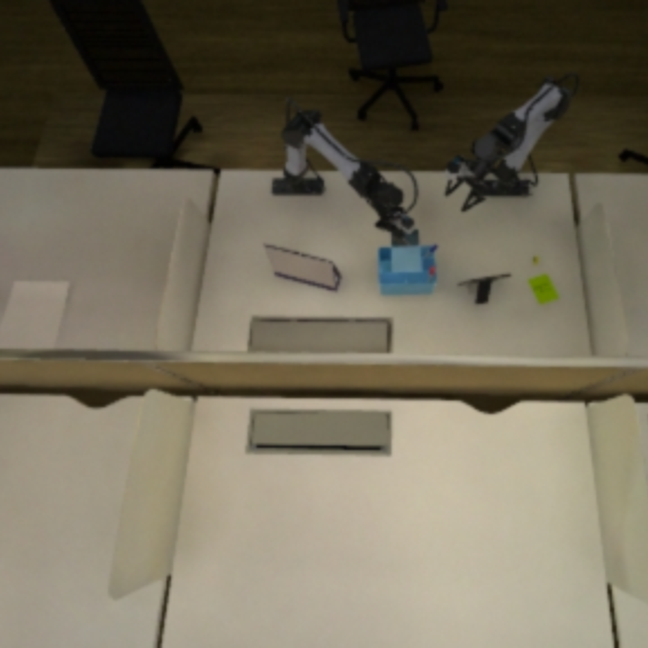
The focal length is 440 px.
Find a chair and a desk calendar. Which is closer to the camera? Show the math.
Chair: pixel (399, 43), depth ≈ 260.4 cm
Desk calendar: pixel (318, 271), depth ≈ 149.7 cm
Depths: 149.7 < 260.4
Closer: desk calendar
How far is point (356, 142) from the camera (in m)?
2.951
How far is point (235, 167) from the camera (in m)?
2.895
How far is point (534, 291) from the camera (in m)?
1.594
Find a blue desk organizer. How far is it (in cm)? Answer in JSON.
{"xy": [399, 280], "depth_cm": 157.4}
